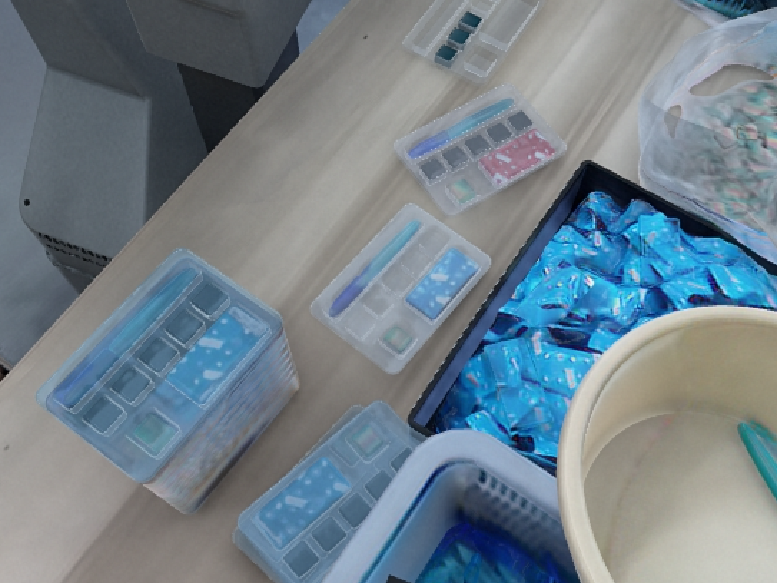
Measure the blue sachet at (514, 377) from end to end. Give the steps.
Actual size: about 7.2 cm
Edges: (502, 340), (531, 426)
Size in pixels = sqrt((531 - 502)^2 + (426 - 340)^2) = 91 px
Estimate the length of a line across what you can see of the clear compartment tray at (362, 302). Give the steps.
Actual size: about 10.5 cm
Edges: (360, 251), (442, 322)
Size in pixels = sqrt((442 - 360)^2 + (322 - 251)^2) = 108 px
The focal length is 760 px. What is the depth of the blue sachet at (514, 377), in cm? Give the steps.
Distance from the camera = focal length * actual size / size in pixels = 760 * 7.2 / 91 = 60.1 cm
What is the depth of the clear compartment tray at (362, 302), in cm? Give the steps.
Distance from the camera = focal length * actual size / size in pixels = 760 * 10.5 / 108 = 73.9 cm
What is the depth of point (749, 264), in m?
0.647
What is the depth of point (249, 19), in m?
0.817
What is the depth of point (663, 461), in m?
0.544
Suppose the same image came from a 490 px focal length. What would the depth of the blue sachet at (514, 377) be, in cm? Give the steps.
Distance from the camera = focal length * actual size / size in pixels = 490 * 7.2 / 91 = 38.8 cm
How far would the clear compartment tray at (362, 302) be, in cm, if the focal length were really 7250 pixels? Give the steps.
Distance from the camera = focal length * actual size / size in pixels = 7250 * 10.5 / 108 = 704.9 cm
